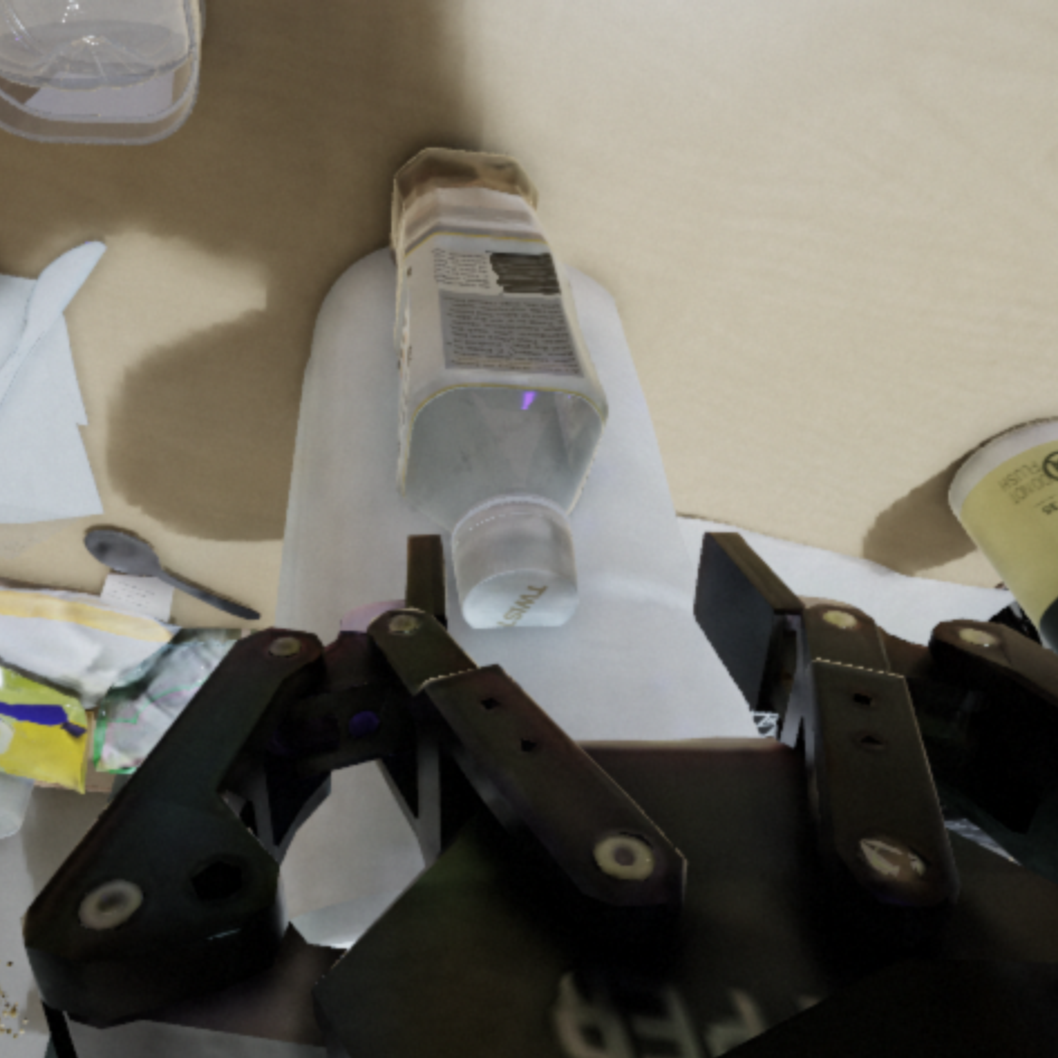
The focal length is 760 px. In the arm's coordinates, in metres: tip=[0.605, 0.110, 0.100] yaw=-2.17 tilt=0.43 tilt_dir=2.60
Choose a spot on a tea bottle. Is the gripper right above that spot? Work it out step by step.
Tea bottle: pixel (457, 332)
Going straight down, the gripper lands at: (537, 435)
Error right in the picture: about -0.020 m
Error up in the picture: about 0.008 m
Picture right, in the arm's axes = (cos(yaw), sin(yaw)) = (cos(-2.17), sin(-2.17)) = (-0.564, -0.826)
Picture up, in the arm's axes = (-sin(yaw), cos(yaw)) = (0.826, -0.564)
Move = error right * picture right + error up * picture up = -0.020 * (-0.564, -0.826) + 0.008 * (0.826, -0.564) = (0.018, 0.012) m
Goal = tip + move = (0.605, 0.110) + (0.018, 0.012) = (0.623, 0.122) m
Distance to move = sqrt(0.018^2 + 0.012^2) = 0.022 m
Lined up (within 0.02 m)? 0.022 >= 0.02, so no
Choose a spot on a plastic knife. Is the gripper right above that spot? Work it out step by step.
Plastic knife: pixel (65, 267)
Going straight down, the gripper lands at: (537, 435)
Error right in the picture: about -0.187 m
Error up in the picture: about -0.039 m, after correcting for the viewing angle (in raw pixels, the point is above the landing spot)
Picture right, in the arm's axes = (cos(yaw), sin(yaw)) = (cos(-2.17), sin(-2.17)) = (-0.564, -0.826)
Picture up, in the arm's axes = (-sin(yaw), cos(yaw)) = (0.826, -0.564)
Move = error right * picture right + error up * picture up = -0.187 * (-0.564, -0.826) + (-0.039) * (0.826, -0.564) = (0.073, 0.176) m
Goal = tip + move = (0.605, 0.110) + (0.073, 0.176) = (0.678, 0.286) m
Distance to move = sqrt(0.073^2 + 0.176^2) = 0.191 m
Lined up (within 0.02 m)? 0.191 >= 0.02, so no
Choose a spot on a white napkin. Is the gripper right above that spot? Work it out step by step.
White napkin: pixel (57, 479)
Going straight down, the gripper lands at: (537, 435)
Error right in the picture: about -0.239 m
Error up in the picture: about -0.170 m
Picture right, in the arm's axes = (cos(yaw), sin(yaw)) = (cos(-2.17), sin(-2.17)) = (-0.564, -0.826)
Picture up, in the arm's axes = (-sin(yaw), cos(yaw)) = (0.826, -0.564)
Move = error right * picture right + error up * picture up = -0.239 * (-0.564, -0.826) + (-0.170) * (0.826, -0.564) = (-0.006, 0.293) m
Goal = tip + move = (0.605, 0.110) + (-0.006, 0.293) = (0.599, 0.403) m
Distance to move = sqrt((-0.006)^2 + 0.293^2) = 0.293 m
Lined up (within 0.02 m)? 0.293 >= 0.02, so no
